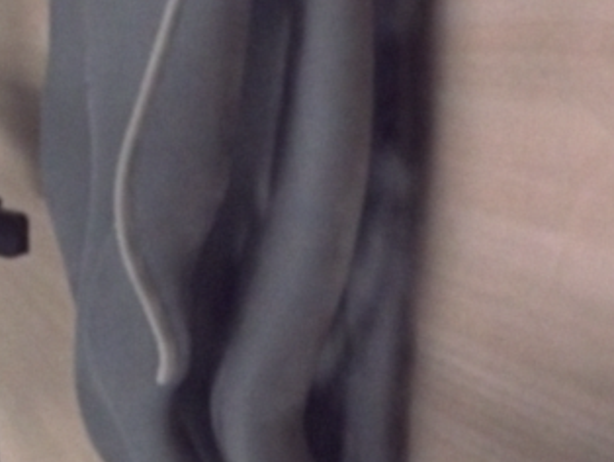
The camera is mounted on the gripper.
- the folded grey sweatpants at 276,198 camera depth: 20.8 cm
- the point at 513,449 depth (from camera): 19.1 cm
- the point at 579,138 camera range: 16.5 cm
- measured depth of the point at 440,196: 20.3 cm
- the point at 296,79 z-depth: 19.9 cm
